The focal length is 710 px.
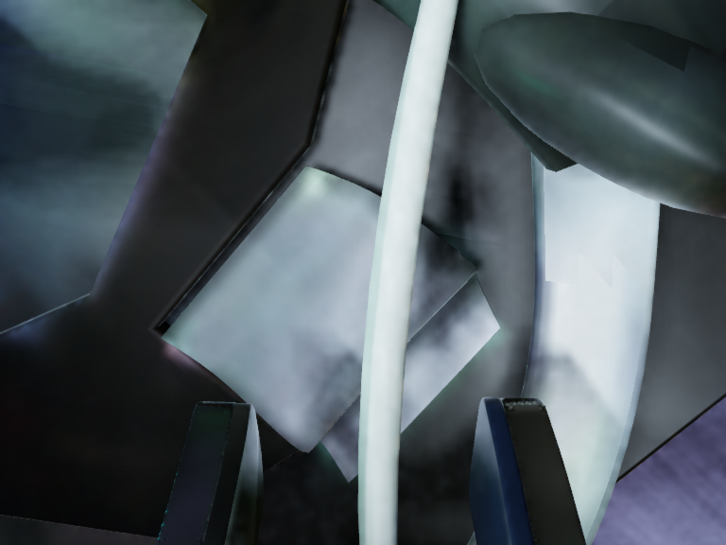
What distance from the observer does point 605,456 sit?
0.112 metres

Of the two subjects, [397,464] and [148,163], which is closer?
[397,464]

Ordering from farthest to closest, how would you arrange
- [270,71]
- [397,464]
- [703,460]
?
[703,460], [270,71], [397,464]

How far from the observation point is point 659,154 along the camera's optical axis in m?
0.066

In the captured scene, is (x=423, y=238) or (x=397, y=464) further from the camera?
(x=423, y=238)

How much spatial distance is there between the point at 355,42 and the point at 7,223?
67 millimetres

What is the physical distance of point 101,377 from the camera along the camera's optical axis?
123 millimetres

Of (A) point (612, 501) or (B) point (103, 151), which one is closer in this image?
(B) point (103, 151)

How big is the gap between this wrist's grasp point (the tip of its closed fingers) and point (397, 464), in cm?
1.4

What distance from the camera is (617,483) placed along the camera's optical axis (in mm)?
1043

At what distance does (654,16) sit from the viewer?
0.071 meters

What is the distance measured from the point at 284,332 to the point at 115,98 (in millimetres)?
47

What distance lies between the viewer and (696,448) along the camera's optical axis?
40.15 inches

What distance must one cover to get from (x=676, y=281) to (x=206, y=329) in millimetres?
78

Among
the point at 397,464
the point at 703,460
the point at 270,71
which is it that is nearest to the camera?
the point at 397,464

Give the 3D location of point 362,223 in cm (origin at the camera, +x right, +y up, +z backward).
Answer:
(0.0, 0.8, -11.2)

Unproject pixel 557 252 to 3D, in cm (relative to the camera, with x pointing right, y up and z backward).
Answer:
(3.1, 0.3, -11.2)

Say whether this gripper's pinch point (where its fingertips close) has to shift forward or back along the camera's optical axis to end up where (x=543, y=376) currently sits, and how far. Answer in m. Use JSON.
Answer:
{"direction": "forward", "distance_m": 0.022}

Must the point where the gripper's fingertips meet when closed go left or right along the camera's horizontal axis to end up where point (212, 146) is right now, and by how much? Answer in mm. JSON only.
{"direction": "left", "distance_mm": 24}

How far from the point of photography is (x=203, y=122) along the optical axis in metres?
0.111

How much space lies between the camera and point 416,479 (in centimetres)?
12.9

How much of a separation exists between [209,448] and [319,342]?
40 mm

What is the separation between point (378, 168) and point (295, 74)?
20mm

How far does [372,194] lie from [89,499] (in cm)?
7.6

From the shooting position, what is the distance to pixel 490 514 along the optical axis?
82mm

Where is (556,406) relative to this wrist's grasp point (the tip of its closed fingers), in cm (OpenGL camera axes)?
(3.0, 0.1, -2.2)

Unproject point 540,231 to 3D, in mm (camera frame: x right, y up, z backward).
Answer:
(28, 6, -112)
